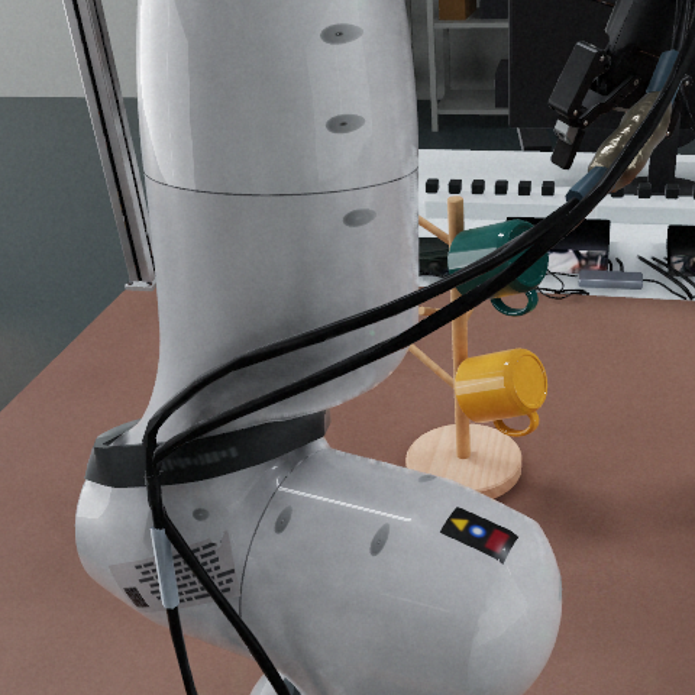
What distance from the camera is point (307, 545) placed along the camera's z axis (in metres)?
0.40

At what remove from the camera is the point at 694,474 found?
1026mm

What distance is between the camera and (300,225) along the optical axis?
340 mm

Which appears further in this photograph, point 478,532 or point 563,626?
point 563,626

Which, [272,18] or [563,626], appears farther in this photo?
[563,626]

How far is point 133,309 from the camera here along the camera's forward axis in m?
1.53

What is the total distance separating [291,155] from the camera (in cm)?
33.0

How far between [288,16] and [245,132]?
4.1 centimetres

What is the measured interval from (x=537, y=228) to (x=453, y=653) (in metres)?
0.18

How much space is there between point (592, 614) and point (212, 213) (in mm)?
662

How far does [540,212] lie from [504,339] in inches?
18.58

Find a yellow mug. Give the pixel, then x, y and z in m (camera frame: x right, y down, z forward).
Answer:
(491,393), at (0.150, 0.048, 0.941)

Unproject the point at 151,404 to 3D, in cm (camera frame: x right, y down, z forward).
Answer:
(-8.6, 2.6, 42.2)

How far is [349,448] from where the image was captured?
1.14m

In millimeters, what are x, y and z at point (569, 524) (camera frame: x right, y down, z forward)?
(241, 192, 973)

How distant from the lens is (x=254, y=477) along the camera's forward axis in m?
0.42

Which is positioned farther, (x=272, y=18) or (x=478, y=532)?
(x=478, y=532)

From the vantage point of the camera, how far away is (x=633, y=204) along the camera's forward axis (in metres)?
1.68
